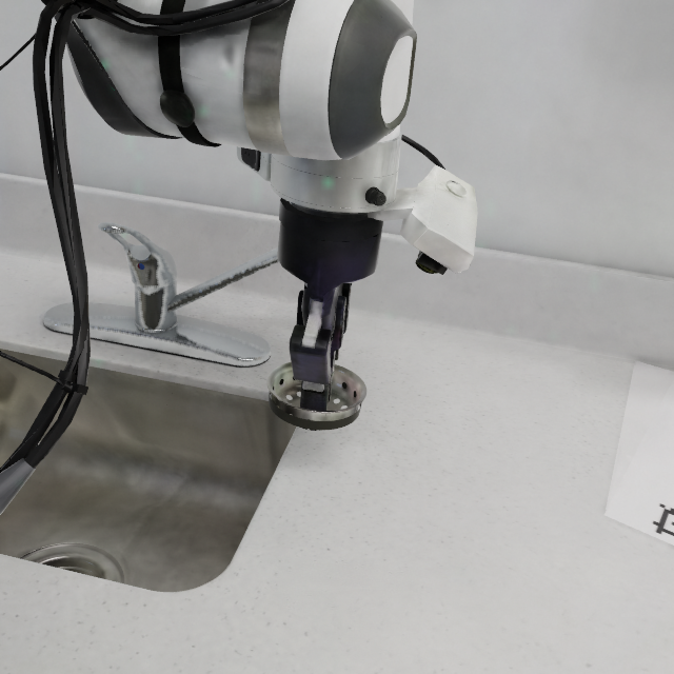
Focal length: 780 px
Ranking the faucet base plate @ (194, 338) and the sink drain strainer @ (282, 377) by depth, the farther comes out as the faucet base plate.
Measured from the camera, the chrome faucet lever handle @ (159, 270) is 77.5 cm away.
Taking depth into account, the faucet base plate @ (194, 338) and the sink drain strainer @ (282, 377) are 19.1 cm apart.
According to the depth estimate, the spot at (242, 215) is 90.5 cm from the camera.
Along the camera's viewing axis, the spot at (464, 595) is 55.2 cm out.
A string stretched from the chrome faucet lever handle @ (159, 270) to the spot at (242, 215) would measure 16.5 cm.
